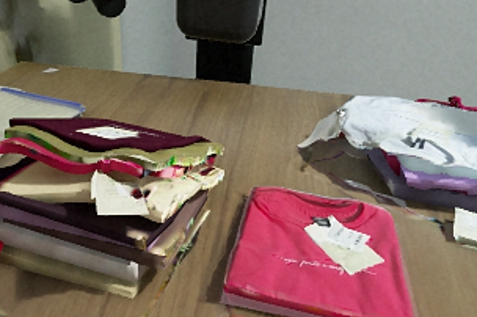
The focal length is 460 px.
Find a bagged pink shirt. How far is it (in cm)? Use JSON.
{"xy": [366, 286], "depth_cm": 49.2}
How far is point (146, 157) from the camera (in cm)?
45.8
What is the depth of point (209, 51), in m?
1.188
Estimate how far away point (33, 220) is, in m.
0.514
